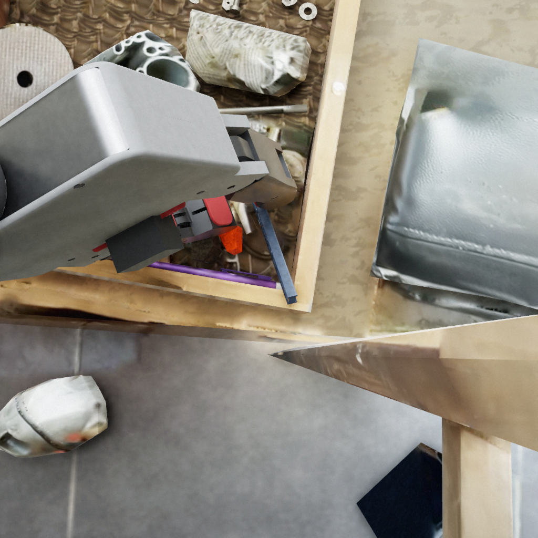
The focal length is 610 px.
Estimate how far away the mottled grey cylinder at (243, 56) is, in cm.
56.6
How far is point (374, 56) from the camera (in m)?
0.636
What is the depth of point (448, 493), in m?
0.336
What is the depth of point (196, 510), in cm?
57.3
